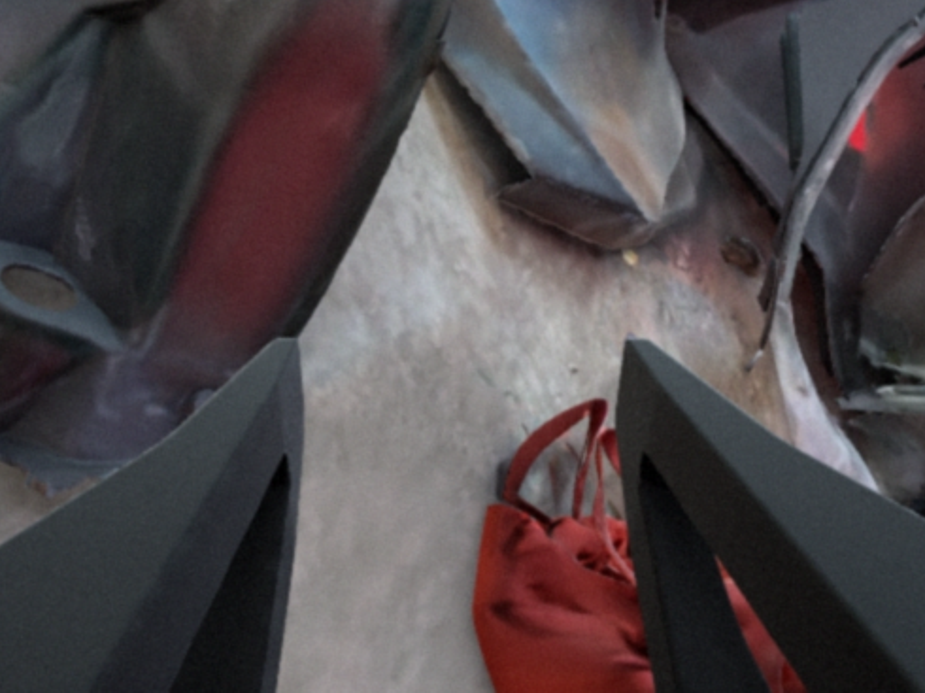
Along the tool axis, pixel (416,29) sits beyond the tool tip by 10 inches.
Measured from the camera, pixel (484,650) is 20 inches away.
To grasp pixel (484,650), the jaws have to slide right.
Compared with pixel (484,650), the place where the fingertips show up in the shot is higher.
